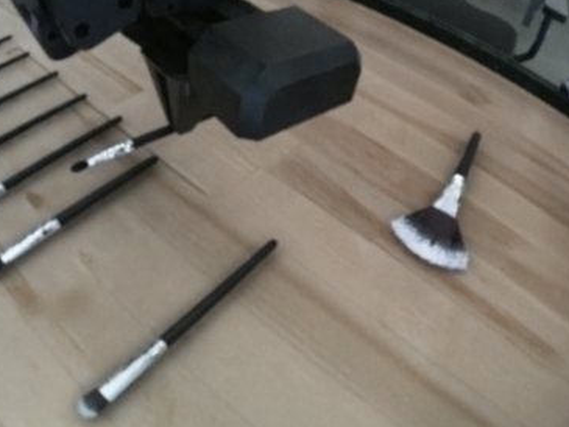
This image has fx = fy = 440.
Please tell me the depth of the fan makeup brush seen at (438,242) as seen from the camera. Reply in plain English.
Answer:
Estimated at 10.7 inches.
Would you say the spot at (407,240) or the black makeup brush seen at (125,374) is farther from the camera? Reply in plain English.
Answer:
The spot at (407,240) is deeper.
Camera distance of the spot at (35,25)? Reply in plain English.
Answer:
5.1 inches.
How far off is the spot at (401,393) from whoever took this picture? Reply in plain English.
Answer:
8.3 inches.
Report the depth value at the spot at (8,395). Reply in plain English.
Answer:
It's 6.8 inches away.
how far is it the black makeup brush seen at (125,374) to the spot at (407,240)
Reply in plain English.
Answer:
About 7.2 inches, straight-line.
